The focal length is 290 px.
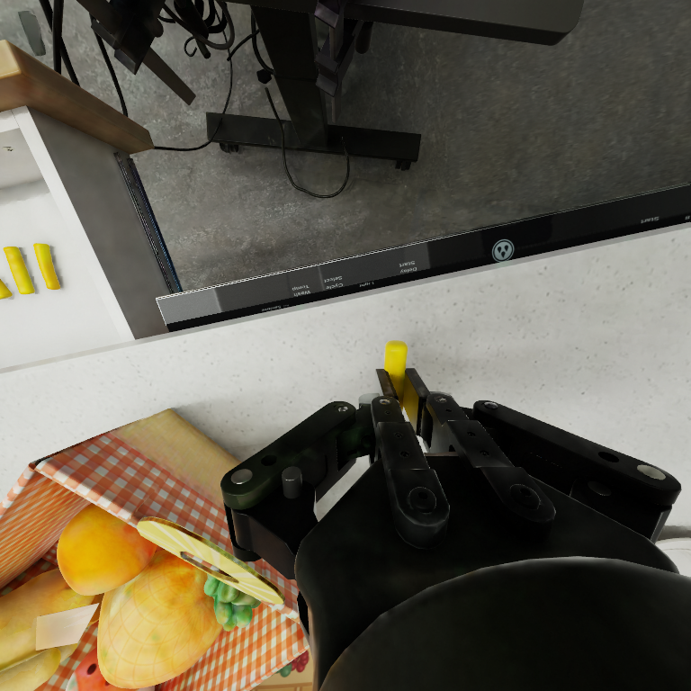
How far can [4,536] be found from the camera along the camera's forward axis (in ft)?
0.518

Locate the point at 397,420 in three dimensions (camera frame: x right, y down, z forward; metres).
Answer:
(0.020, 0.029, 0.110)

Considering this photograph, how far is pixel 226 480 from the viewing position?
0.081 m

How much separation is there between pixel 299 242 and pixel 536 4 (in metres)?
0.827

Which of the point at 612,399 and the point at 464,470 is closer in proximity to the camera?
the point at 464,470

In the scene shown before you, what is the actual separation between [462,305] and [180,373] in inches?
8.58

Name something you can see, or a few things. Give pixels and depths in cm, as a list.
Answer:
- yellow fry (18, 264): 33.6 cm

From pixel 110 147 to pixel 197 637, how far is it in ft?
1.461

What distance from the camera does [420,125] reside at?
0.908m

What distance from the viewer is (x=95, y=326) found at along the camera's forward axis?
0.370 metres

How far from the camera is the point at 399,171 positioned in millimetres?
947

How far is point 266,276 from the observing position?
0.858 feet

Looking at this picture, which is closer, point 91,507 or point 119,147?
point 91,507

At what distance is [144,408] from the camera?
229mm

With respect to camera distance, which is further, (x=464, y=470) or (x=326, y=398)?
(x=326, y=398)

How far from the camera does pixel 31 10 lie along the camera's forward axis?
808 mm

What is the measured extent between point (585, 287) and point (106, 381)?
1.189 ft

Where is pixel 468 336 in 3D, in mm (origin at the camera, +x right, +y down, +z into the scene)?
(92, -6, 215)
